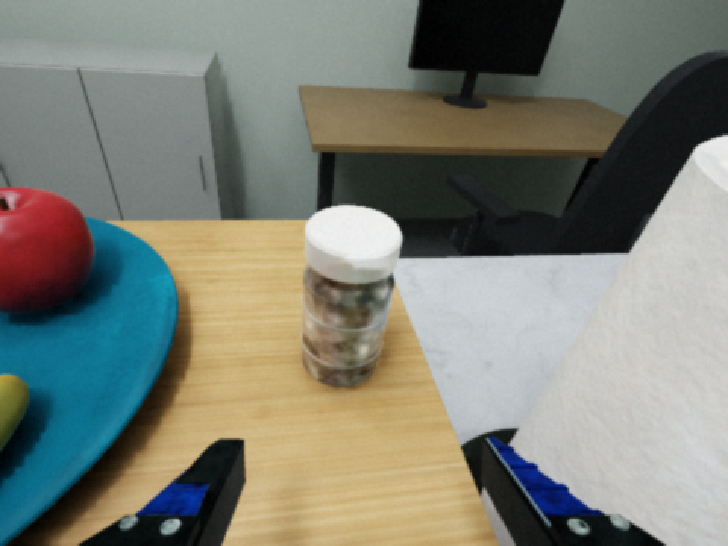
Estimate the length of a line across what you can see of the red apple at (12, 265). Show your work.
Physical size ≈ 7.0 cm
Endpoints: (12, 186), (12, 313)
Size in pixels = 313 - 186 = 127 px
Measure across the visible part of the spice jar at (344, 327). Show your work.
Physical size ≈ 4.1 cm
Endpoints: (301, 323), (384, 332)
Size in pixels = √((384 - 301)² + (332 - 323)²) = 83 px
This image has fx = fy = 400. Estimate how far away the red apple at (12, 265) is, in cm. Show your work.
Distance from the camera = focal length · physical size / size in pixels = 400 · 7.0 / 127 = 22.0 cm
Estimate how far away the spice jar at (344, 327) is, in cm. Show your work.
Distance from the camera = focal length · physical size / size in pixels = 400 · 4.1 / 83 = 19.8 cm
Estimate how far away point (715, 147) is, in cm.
15.1
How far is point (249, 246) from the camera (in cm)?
30.9
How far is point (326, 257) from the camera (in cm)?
16.3
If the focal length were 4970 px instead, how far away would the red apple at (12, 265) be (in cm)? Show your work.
Distance from the camera = focal length · physical size / size in pixels = 4970 · 7.0 / 127 = 273.9 cm
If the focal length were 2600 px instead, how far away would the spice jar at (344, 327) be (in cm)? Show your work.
Distance from the camera = focal length · physical size / size in pixels = 2600 · 4.1 / 83 = 128.4 cm
